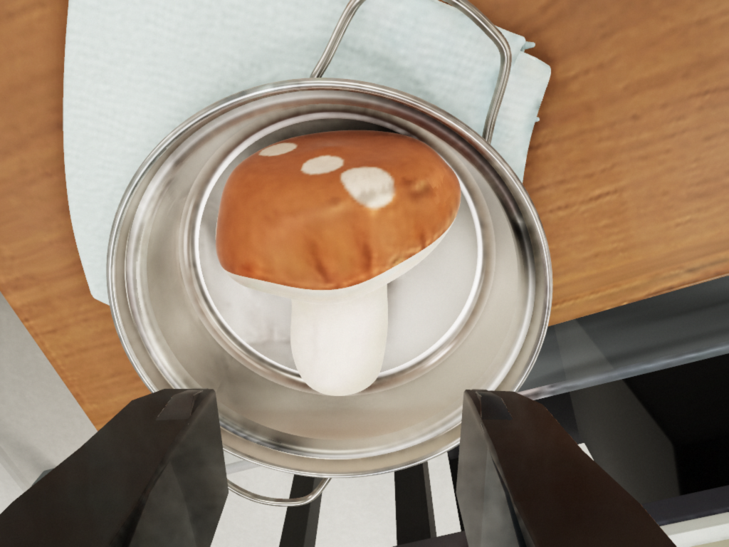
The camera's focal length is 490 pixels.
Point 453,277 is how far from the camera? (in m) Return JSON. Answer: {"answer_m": 0.140}
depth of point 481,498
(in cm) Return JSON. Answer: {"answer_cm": 7.2}
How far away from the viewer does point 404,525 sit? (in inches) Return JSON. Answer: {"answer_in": 14.0}
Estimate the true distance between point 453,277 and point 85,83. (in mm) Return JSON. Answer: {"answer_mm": 109}
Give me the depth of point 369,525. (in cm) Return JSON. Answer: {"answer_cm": 113.9}
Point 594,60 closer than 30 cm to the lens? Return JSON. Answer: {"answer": true}
